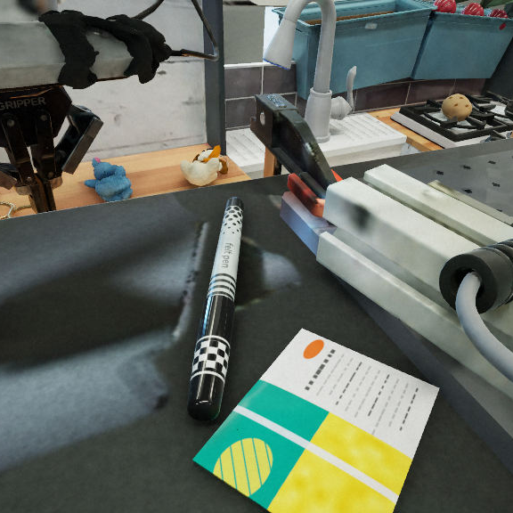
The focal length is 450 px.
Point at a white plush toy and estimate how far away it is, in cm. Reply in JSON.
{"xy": [203, 174], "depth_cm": 56.2}
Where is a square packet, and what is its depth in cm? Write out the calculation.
Position in the image: (360, 411)
Opposite edges: (241, 400), (407, 472)
Size in pixels = √((407 − 241)² + (472 − 400)²) = 181 px
Physical size ≈ 5.9 cm
Distance = focal length × physical size / size in pixels = 450 × 5.9 / 181 = 14.7 cm
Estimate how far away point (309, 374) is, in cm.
16.9
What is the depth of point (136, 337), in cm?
18.0
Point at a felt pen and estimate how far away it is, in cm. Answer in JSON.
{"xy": [210, 368], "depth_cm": 15.5}
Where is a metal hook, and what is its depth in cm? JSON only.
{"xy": [11, 211], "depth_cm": 44.2}
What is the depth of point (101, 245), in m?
0.224
